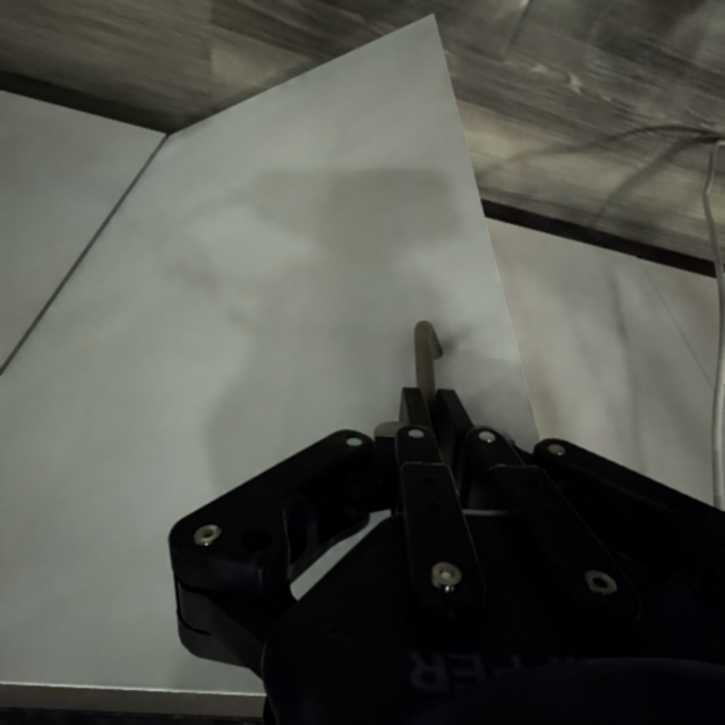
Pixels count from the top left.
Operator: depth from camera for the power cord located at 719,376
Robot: 47.9 centimetres
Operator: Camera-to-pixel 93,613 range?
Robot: 20.2 centimetres
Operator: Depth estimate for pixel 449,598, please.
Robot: 6.6 centimetres
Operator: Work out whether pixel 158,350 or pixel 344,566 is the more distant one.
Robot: Pixel 158,350
